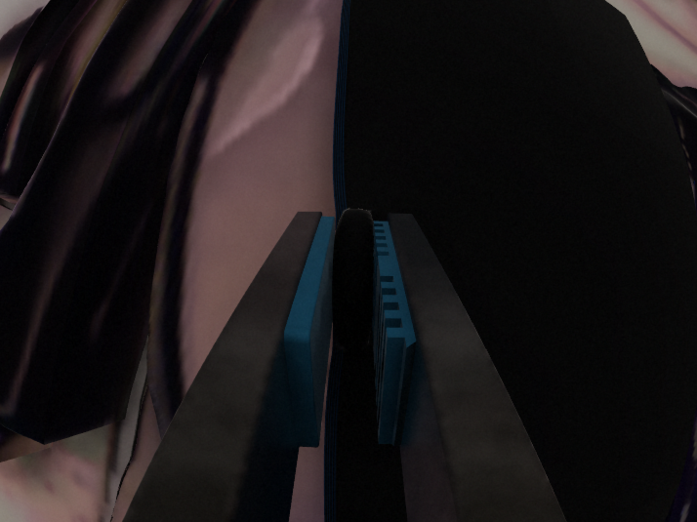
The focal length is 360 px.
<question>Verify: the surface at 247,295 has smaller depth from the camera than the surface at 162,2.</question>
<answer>Yes</answer>
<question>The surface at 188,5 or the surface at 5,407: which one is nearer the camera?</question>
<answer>The surface at 5,407 is closer.</answer>
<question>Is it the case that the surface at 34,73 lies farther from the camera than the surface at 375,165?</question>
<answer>Yes</answer>
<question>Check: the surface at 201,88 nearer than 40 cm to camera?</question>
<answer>Yes</answer>
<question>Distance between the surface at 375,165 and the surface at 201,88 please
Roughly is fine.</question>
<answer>I'd say 13 cm.</answer>
